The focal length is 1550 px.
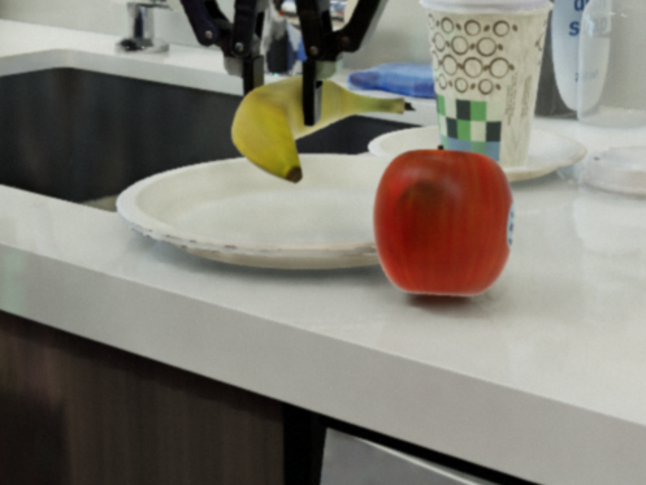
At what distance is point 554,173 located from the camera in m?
1.056

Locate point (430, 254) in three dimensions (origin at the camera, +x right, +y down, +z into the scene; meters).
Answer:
(0.052, 0.006, 0.748)

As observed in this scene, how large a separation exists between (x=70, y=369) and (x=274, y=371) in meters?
0.176

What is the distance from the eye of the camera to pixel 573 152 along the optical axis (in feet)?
3.461

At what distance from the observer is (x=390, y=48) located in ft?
4.709

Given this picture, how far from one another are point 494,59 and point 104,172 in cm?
69.2

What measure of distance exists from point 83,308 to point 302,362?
162 mm

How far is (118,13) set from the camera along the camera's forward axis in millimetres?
1678

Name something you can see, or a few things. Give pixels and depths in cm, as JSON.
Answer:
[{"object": "banana", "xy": [268, 131], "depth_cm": 82.1}, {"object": "clear soap pump bottle", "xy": [627, 79], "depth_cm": 118.7}, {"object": "red apple", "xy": [464, 245], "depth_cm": 74.6}]

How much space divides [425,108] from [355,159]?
315 mm

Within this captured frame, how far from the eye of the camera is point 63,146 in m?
1.635

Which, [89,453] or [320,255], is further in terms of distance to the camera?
[89,453]

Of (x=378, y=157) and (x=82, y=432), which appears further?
(x=378, y=157)

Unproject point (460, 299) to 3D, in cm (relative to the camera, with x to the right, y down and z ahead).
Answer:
(7.0, 2.9, 78.9)

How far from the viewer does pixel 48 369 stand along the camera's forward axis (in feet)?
2.988

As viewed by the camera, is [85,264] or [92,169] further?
[92,169]

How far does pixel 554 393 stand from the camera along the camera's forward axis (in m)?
0.662

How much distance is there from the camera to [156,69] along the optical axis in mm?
1522
